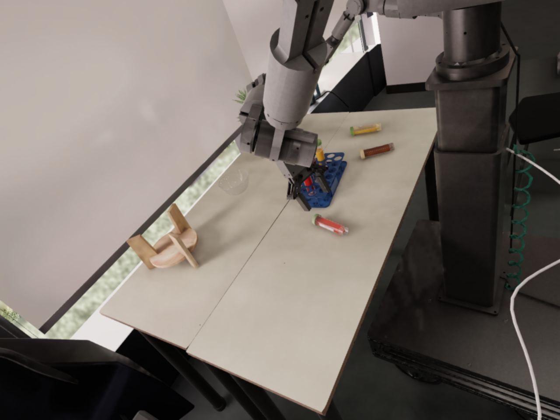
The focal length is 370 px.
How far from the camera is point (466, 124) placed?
2.602 ft

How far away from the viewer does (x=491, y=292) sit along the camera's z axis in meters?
1.090

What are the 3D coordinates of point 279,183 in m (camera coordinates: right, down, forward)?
(-0.001, -0.101, 1.385)

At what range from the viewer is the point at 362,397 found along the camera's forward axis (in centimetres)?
146.6

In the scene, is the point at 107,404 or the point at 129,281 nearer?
the point at 107,404

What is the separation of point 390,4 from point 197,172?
41.84 inches

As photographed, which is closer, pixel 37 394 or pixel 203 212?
pixel 37 394

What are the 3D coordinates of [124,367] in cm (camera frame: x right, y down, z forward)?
(-44.2, 44.7, 104.7)

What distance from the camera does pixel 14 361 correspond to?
93.1 cm

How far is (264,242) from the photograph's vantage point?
1157 mm

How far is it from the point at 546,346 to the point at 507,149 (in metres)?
0.575

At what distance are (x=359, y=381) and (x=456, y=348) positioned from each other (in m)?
0.558

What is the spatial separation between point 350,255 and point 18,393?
92.3cm

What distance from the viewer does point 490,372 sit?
1.009 metres

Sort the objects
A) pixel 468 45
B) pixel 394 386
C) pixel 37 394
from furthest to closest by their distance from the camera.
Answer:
pixel 394 386
pixel 37 394
pixel 468 45

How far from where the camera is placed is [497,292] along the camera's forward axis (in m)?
1.163

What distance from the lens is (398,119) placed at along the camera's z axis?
1.456 meters
